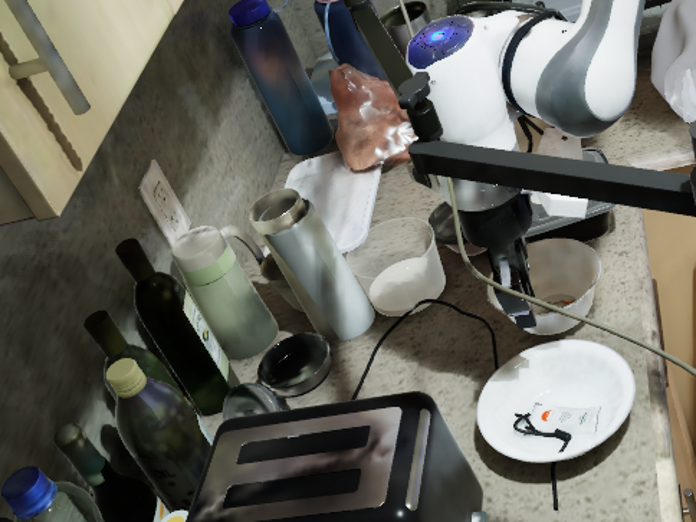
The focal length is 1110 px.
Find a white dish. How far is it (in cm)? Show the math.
Pixel: (561, 364)
Opposite edges: (484, 437), (628, 365)
Size in the image = sqrt((628 - 484)^2 + (437 - 365)^2) = 161 px
Real size: about 17.9 cm
Distance from the camera = focal length * real size / size in the image = 1110 * 17.9 / 161 = 123.4 cm
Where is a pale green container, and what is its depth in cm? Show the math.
Pixel: (194, 261)
Opposite edges: (201, 226), (266, 347)
Size in the image = sqrt((266 - 201)^2 + (347 - 226)^2) = 137 px
Real size: about 19.1 cm
Distance from the camera = focal length * real size / size in the image = 1110 * 19.1 / 137 = 154.8 cm
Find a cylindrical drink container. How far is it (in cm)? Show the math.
Pixel: (338, 314)
Opposite edges: (268, 192), (356, 337)
Size in the image = sqrt((356 - 268)^2 + (337 - 192)^2) = 170 px
Real size: about 23.0 cm
Distance from the camera = focal length * real size / size in the image = 1110 * 23.0 / 170 = 150.2 cm
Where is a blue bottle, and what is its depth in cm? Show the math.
Pixel: (291, 112)
Opposite edges: (254, 84), (304, 67)
Size in the image = sqrt((304 - 254)^2 + (84 - 67)^2) = 53 px
Real size: about 8.7 cm
Distance from the camera = focal length * real size / size in the image = 1110 * 8.7 / 53 = 182.2 cm
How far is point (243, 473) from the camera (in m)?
1.089
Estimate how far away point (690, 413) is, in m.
1.956
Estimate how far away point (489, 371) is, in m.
1.361
